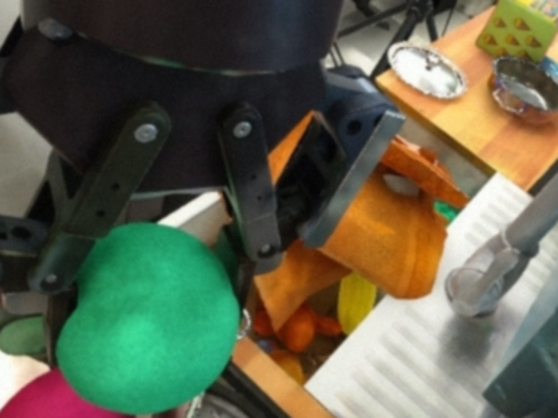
**Question:** The green ball at column 118, row 335 is how far from the camera, in m?
**Answer:** 0.18

**Question:** What is the distance between the camera and pixel column 13, row 163, in m?
**Answer:** 1.15

**Question:** What distance is there between the green ball at column 118, row 335 and pixel column 8, row 407, in m?
**Answer:** 0.12

**Question:** Give an estimate of the distance between pixel column 354, row 123 and pixel column 278, row 118. Use m.
**Answer:** 0.03

**Question:** From this vantage point, how far off is pixel column 8, row 407, in m?
**Answer:** 0.27

**Question:** Quick one: depth of pixel column 278, row 118, in m?
**Answer:** 0.17

**Question:** How big is the depth gap between pixel column 3, row 154 and pixel column 354, row 123, in m?
**Answer:** 0.97

**Question:** What's the depth of pixel column 432, row 144 in this frame, in m?
**Answer:** 0.62

